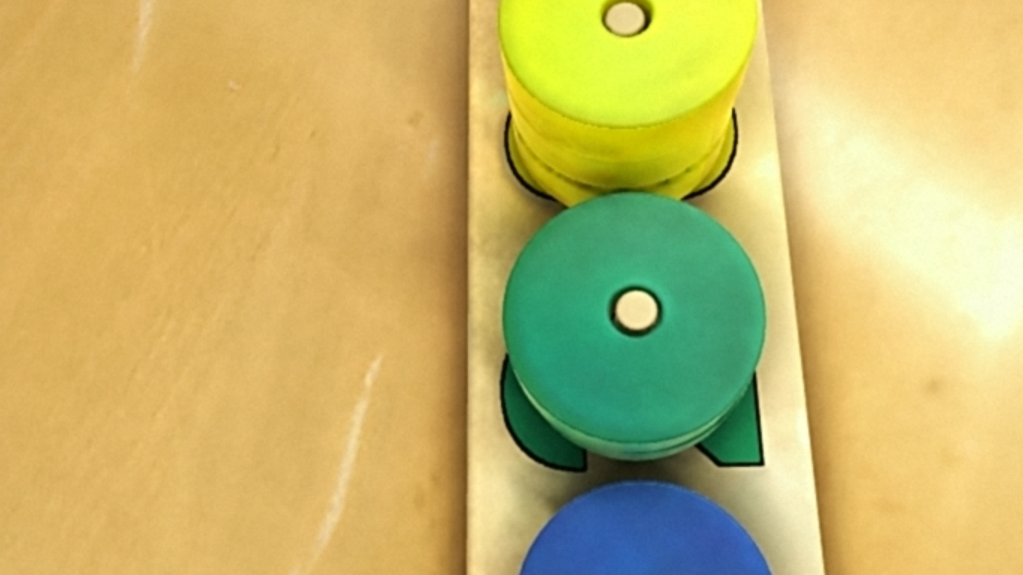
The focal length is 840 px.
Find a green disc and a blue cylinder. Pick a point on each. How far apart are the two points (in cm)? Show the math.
Green disc: pixel (629, 230), depth ≈ 12.1 cm
Blue cylinder: pixel (605, 533), depth ≈ 12.0 cm
Offset in the image plane ≈ 4.3 cm
Depth offset = 12.1 - 12.0 = 0.1 cm
Total distance = √(offset in the image plane² + depth offset²) = √(4.3² + 0.1²) = 4.3 cm
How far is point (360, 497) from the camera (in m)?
0.147
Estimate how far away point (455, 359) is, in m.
0.152
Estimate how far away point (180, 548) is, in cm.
14.8
